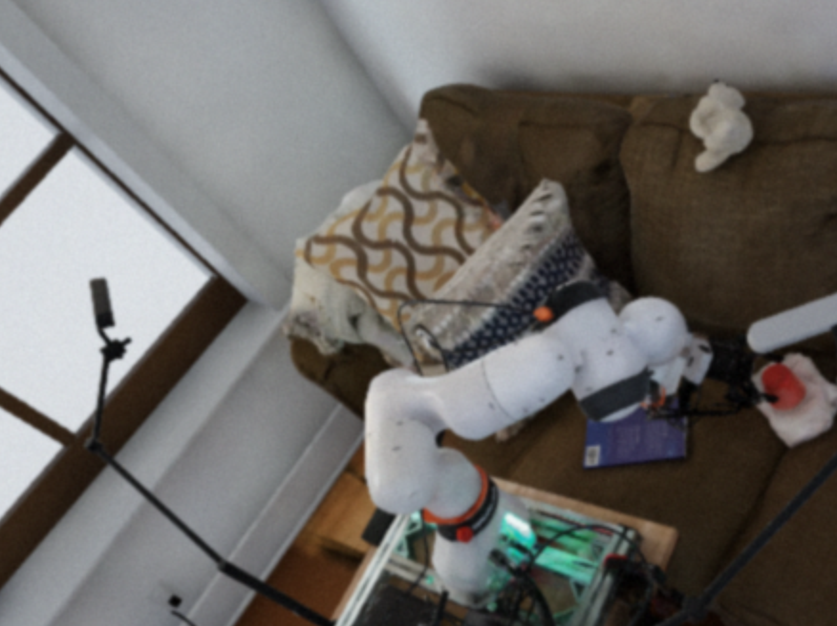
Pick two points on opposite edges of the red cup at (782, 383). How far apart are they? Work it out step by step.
Real size ~ 10.2 cm
Endpoints: (774, 364), (793, 408)
Size in the image = sqrt((793 - 774)**2 + (408 - 364)**2) = 48 px
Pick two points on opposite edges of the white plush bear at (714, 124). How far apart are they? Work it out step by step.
Real size ~ 12.2 cm
Endpoints: (689, 128), (750, 120)
Size in the image = sqrt((750 - 689)**2 + (128 - 120)**2) = 62 px
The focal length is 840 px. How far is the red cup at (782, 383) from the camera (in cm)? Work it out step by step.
Depth = focal length * real size / size in the image = 840 * 10.2 / 48 = 178.5 cm
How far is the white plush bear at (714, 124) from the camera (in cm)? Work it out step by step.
Depth = focal length * real size / size in the image = 840 * 12.2 / 62 = 165.3 cm
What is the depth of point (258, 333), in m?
2.63
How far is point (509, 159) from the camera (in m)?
2.06
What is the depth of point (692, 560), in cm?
165.8
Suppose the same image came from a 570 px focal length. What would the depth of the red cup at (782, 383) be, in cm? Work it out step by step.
Depth = focal length * real size / size in the image = 570 * 10.2 / 48 = 121.1 cm
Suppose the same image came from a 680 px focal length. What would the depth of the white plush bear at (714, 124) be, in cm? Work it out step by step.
Depth = focal length * real size / size in the image = 680 * 12.2 / 62 = 133.8 cm
